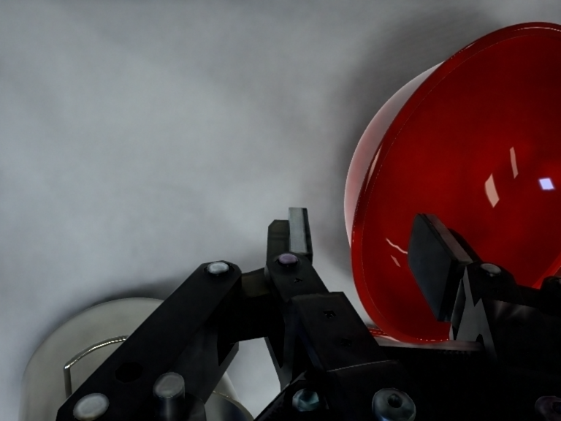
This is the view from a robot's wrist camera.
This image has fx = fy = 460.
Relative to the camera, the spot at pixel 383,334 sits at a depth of 295 millimeters.
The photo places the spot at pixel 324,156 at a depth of 233 millimeters.
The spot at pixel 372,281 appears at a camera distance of 236 millimeters.
